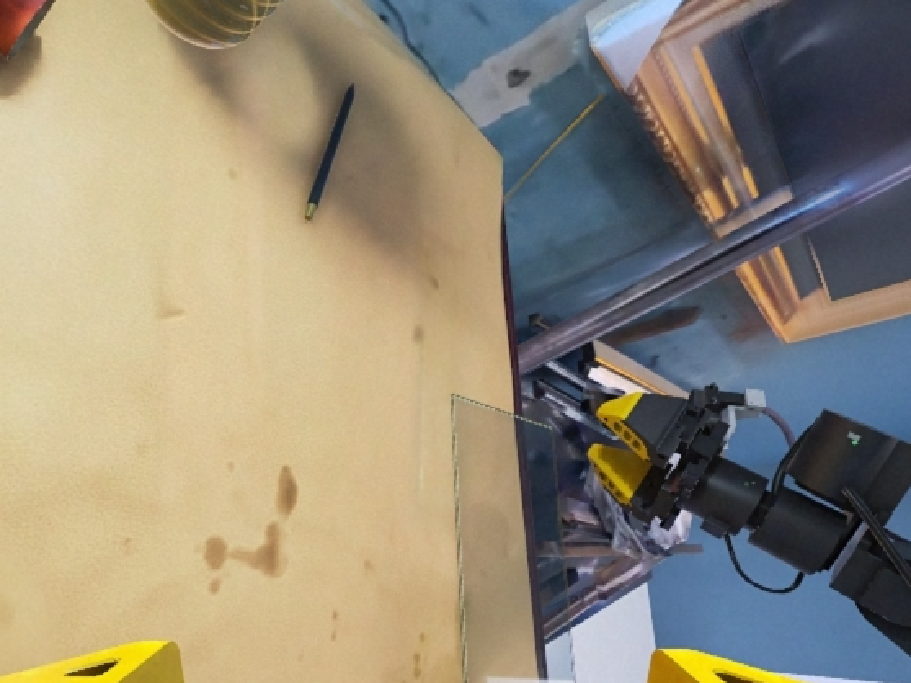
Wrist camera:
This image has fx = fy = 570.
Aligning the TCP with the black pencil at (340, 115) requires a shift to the left.
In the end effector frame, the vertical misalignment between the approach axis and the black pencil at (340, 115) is 128mm up.
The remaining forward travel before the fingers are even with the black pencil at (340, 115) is 412mm.
